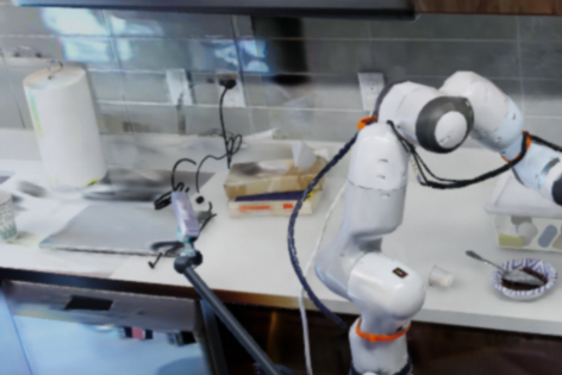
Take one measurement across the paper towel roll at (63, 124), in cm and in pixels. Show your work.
Real span ≈ 17.9 cm
Edges: (35, 132), (95, 116)
Apparent span = √((95 − 35)² + (132 − 116)²) = 62 px
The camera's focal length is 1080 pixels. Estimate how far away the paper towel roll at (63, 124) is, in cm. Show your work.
Depth = focal length × real span / apparent span = 1080 × 17.9 / 62 = 311.8 cm
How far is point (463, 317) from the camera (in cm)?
244.0
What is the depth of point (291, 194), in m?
2.953
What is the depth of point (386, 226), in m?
1.977
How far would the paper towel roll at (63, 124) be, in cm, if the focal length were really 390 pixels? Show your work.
Depth = focal length × real span / apparent span = 390 × 17.9 / 62 = 112.6 cm
